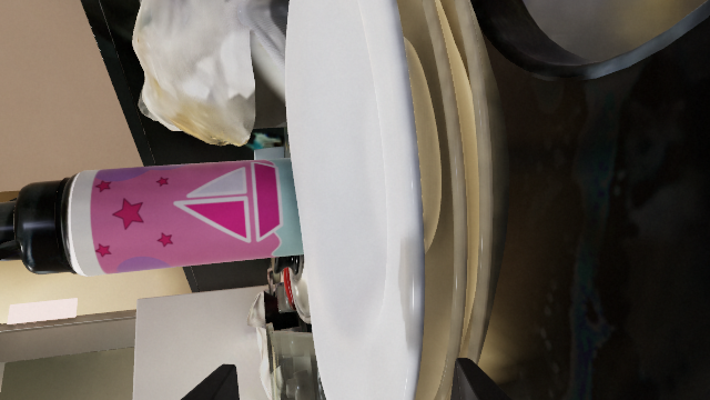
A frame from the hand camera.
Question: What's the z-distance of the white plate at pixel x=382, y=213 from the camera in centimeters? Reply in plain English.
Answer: Depth: 25.3 centimetres.

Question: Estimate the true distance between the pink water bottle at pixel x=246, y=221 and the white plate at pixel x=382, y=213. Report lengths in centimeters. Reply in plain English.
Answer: It comes to 12.3 centimetres.

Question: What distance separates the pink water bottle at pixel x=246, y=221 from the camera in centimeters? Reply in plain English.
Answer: Around 34.3 centimetres.

